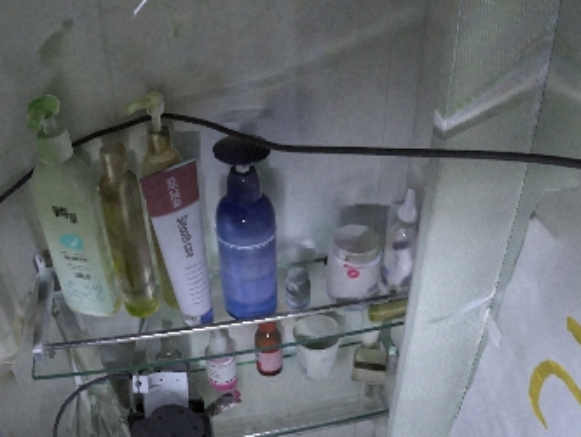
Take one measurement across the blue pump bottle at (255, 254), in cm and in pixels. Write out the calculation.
Physical size ≈ 6.3 cm
Edge pixels: (218, 256), (277, 253)
Apparent size = √((277 − 218)² + (256 − 253)²) = 59 px
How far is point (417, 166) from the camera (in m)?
0.689
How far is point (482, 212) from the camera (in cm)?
46.7
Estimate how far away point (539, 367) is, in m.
0.450
